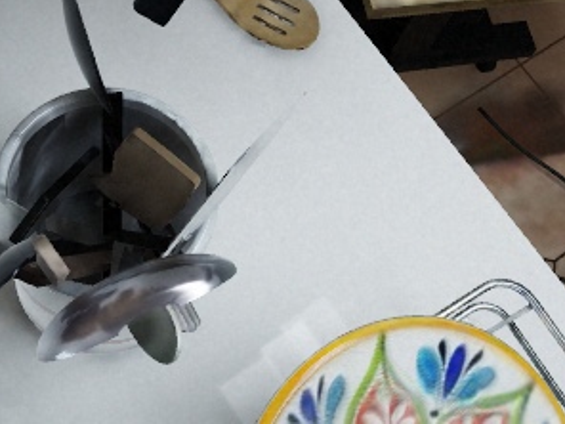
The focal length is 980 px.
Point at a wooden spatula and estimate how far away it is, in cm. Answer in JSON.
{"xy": [146, 167], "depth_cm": 52.9}
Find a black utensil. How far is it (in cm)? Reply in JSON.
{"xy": [83, 163], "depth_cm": 60.6}
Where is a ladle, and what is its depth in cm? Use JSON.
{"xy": [107, 300], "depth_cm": 44.5}
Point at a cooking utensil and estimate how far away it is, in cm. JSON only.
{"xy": [134, 237], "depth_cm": 65.4}
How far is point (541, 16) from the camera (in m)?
2.180
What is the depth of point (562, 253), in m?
1.934
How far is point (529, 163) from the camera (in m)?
2.009
